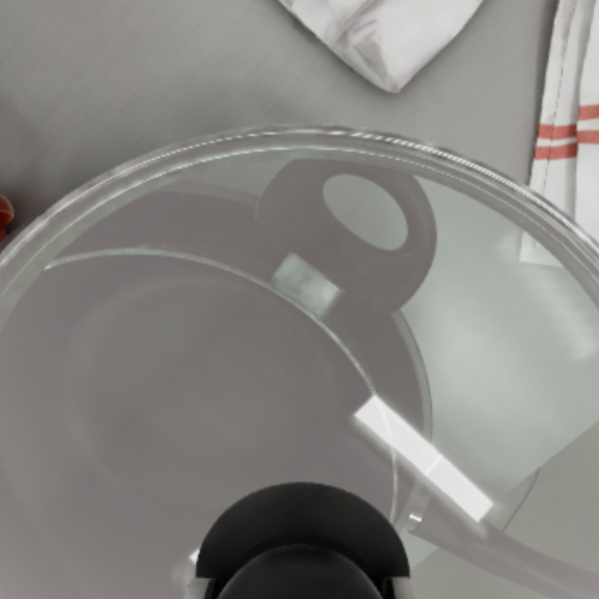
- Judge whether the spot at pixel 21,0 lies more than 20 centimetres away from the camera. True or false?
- True
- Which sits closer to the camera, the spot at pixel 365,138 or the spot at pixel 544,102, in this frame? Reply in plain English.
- Out of the spot at pixel 365,138 and the spot at pixel 544,102, closest to the camera is the spot at pixel 365,138.
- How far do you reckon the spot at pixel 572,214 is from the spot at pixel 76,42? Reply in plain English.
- The vector from the spot at pixel 572,214 to the spot at pixel 76,42 has a length of 33.9 centimetres.
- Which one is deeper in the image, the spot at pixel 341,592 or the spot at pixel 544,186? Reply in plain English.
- Checking the spot at pixel 544,186 against the spot at pixel 341,592, the farther from the camera turns out to be the spot at pixel 544,186.
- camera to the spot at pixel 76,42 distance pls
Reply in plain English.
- The scene depth at the spot at pixel 76,42 is 28.0 centimetres.
